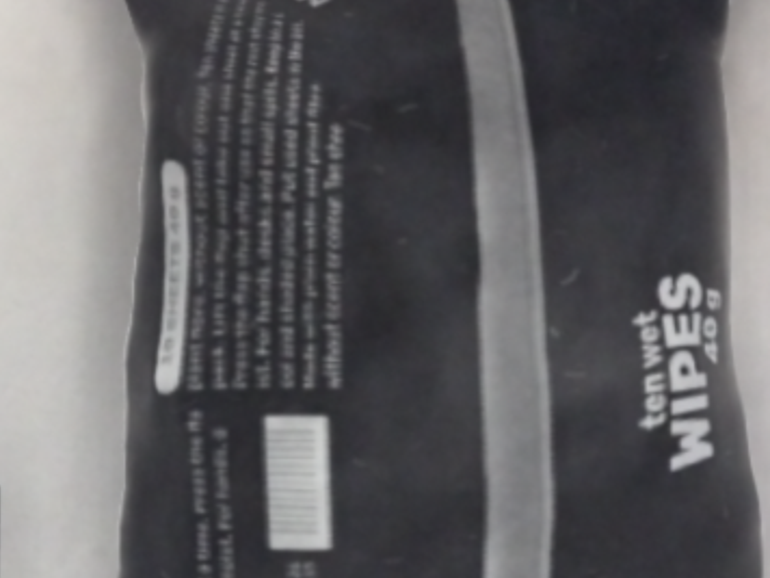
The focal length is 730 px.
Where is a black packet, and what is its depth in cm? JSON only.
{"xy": [530, 284], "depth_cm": 8.0}
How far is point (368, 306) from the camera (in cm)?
7.9
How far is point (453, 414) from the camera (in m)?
0.079
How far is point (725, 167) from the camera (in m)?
0.095
